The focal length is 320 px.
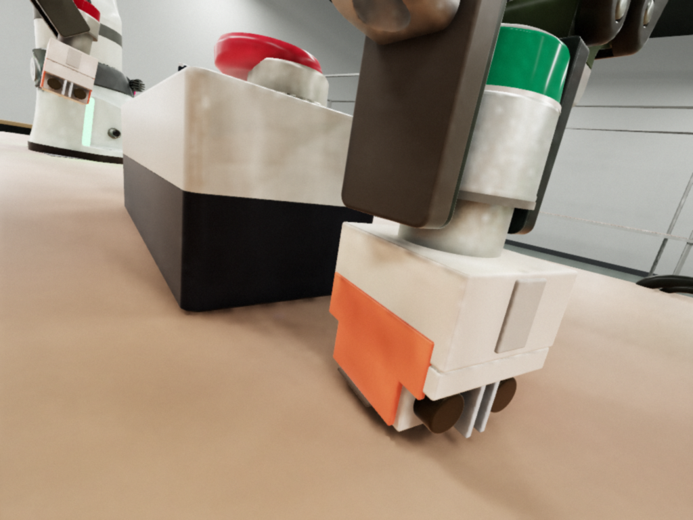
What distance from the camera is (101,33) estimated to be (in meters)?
0.502

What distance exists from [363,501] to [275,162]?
0.083 metres

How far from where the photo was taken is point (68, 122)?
1.643ft

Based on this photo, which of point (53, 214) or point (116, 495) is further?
point (53, 214)

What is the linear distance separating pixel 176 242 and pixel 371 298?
63 millimetres

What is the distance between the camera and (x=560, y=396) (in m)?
0.085

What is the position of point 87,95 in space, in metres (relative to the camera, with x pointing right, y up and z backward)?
(-0.221, 0.141, -0.274)

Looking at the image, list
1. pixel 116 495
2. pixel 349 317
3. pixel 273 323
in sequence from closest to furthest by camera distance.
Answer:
pixel 116 495 → pixel 349 317 → pixel 273 323

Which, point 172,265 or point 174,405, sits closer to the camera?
point 174,405

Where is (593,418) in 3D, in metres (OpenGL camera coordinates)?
(0.060, -0.039, -0.078)

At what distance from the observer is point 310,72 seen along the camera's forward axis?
0.339 ft

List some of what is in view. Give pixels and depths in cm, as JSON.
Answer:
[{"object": "red button switch", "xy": [80, 70], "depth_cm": 26.1}, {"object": "green button switch", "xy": [408, 349], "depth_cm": 5.4}]

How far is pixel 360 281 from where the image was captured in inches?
2.68

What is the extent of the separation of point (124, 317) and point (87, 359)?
0.019m

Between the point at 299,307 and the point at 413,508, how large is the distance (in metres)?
0.072

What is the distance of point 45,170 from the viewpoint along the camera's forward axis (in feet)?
1.073

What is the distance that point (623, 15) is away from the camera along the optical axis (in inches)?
2.42

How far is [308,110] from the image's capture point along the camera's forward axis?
9.6 cm
